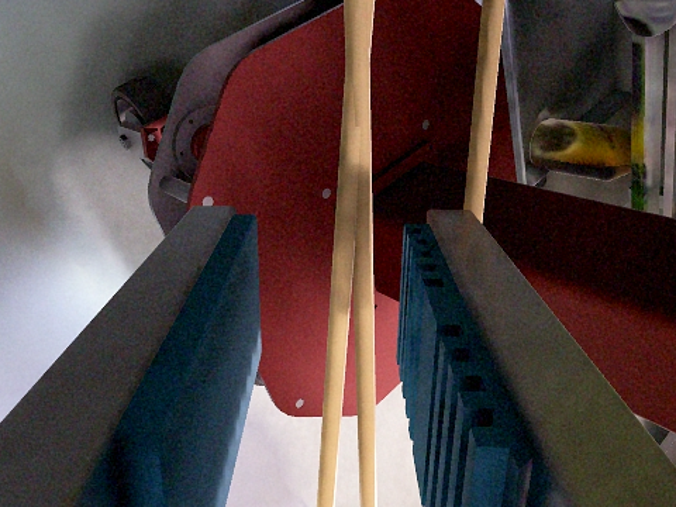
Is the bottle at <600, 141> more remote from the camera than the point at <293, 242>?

yep

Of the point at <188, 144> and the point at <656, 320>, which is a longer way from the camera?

point at <188, 144>

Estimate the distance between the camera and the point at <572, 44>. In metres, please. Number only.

1.093

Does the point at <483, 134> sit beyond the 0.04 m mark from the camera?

yep

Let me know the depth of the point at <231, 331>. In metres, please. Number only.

0.061

